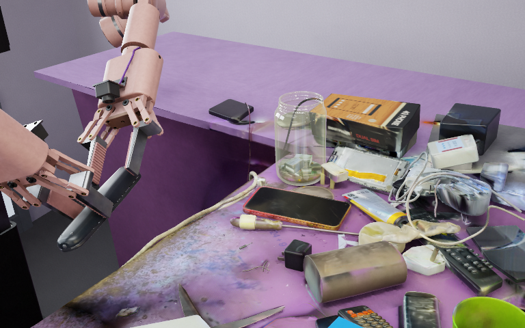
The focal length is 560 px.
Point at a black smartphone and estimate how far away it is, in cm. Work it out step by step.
Location: (269, 203)
Edges: (248, 198), (345, 217)
Size in pixels = √((345 − 248)² + (217 − 198)²) = 99 px
Real size ≈ 16.7 cm
Depth = focal length × real size ÷ size in pixels = 560 × 16.7 ÷ 99 = 94.5 cm
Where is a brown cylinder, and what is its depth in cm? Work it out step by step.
Location: (382, 262)
Edges: (307, 280), (404, 258)
Size in pixels = √((404 − 307)² + (280 − 258)²) = 99 px
Real size ≈ 12.9 cm
Depth = focal length × real size ÷ size in pixels = 560 × 12.9 ÷ 99 = 73.0 cm
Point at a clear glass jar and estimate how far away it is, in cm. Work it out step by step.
Location: (307, 106)
Edges: (300, 91), (300, 185)
Size in pixels = 185 − 91 = 94 px
Real size ≈ 16.7 cm
Depth = focal length × real size ÷ size in pixels = 560 × 16.7 ÷ 94 = 99.5 cm
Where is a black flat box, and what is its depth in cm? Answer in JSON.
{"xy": [235, 108], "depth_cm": 123.4}
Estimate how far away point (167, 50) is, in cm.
175.2
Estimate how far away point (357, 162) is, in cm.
100.6
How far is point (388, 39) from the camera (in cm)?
217.4
